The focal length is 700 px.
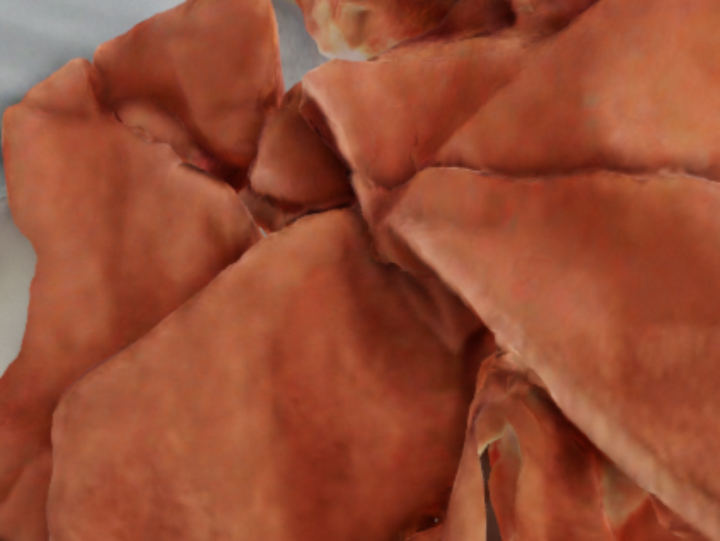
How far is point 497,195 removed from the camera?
0.723ft

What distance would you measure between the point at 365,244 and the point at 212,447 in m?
0.09

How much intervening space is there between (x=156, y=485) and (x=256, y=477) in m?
0.03

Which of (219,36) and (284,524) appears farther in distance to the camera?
(219,36)

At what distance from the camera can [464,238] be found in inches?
8.78

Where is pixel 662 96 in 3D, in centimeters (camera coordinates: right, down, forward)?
(9.2, -5.1, 21.3)

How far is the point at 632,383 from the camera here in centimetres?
19.2

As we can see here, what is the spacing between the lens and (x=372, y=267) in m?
0.25

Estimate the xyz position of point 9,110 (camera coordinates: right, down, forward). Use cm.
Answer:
(-15.0, -6.7, 31.7)

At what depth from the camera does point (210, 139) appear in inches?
11.28

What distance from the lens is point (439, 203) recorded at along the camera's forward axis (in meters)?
0.23

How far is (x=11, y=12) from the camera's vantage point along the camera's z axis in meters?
0.35

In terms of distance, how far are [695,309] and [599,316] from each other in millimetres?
26

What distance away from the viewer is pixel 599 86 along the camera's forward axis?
21.5 cm

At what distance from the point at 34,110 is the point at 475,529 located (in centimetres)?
26.0
